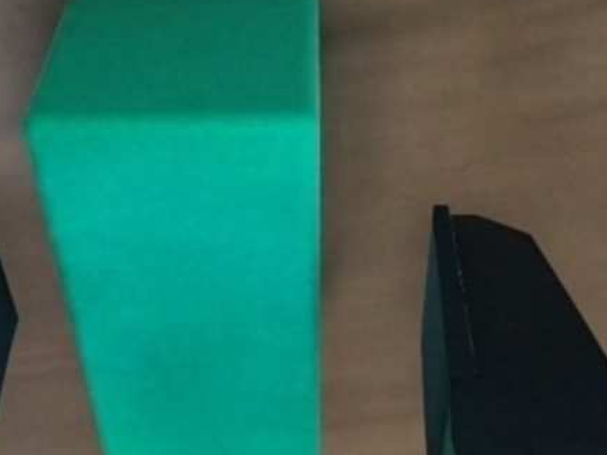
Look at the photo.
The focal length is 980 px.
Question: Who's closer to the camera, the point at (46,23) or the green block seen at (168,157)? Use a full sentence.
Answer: Of the two, the point at (46,23) and the green block seen at (168,157), the one nearest the camera is the green block seen at (168,157).

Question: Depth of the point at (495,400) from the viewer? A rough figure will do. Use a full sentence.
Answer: Looking through the camera, the point at (495,400) is about 9cm away.

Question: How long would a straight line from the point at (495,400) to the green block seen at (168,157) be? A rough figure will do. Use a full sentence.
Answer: The distance of the point at (495,400) from the green block seen at (168,157) is about 4cm.

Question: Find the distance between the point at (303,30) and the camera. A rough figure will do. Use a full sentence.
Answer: In this image, the depth of the point at (303,30) is roughly 11cm.

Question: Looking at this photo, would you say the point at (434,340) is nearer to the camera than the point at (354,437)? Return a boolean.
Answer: True

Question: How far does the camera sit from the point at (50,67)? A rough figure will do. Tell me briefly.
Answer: The point at (50,67) sits 10cm from the camera.

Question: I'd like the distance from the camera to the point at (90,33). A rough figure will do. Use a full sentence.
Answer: Seen from the camera, the point at (90,33) lies at a depth of 11cm.

